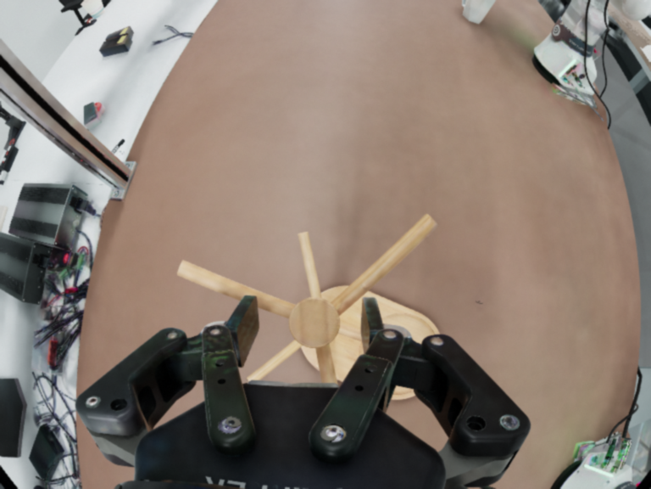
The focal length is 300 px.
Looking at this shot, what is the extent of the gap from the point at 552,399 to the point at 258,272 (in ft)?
1.861

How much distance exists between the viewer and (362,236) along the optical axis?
0.454 meters

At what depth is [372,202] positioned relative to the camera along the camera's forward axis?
46.9cm

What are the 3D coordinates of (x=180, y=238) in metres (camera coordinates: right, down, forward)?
(-0.240, -0.011, 0.454)

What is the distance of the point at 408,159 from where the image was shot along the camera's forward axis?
49.1 centimetres

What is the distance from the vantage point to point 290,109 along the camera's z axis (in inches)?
20.46

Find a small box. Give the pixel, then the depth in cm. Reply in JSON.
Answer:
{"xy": [95, 114], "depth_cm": 52.3}

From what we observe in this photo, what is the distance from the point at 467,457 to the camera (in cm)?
6.1

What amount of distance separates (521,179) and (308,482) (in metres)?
0.608

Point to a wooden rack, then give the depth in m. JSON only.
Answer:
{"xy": [332, 347], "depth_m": 0.398}

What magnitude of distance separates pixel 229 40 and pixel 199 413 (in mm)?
780

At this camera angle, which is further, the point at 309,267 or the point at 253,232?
the point at 253,232

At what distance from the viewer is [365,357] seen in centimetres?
9.2

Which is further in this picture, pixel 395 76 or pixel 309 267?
pixel 395 76

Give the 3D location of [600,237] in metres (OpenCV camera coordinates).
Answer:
(0.603, -0.016, 0.454)

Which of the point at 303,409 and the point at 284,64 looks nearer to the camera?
the point at 303,409

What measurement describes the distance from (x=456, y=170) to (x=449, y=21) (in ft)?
1.704

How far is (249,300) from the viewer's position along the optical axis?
0.148 m

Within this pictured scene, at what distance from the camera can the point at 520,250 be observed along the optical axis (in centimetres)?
44.7
